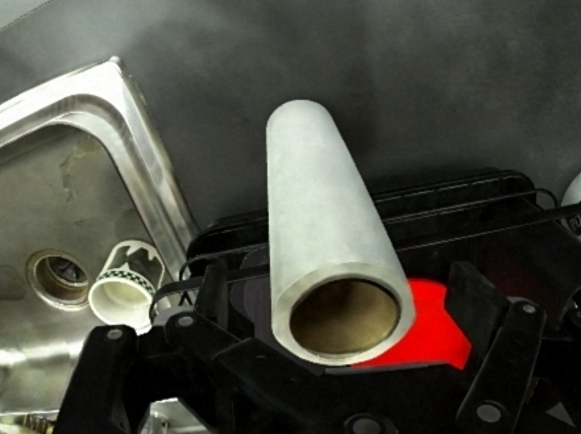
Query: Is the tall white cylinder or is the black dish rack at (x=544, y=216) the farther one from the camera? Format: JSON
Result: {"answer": "black dish rack"}
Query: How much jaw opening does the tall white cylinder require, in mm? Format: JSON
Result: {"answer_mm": 49}
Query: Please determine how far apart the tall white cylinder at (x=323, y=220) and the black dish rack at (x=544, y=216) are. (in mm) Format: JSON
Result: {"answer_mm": 158}
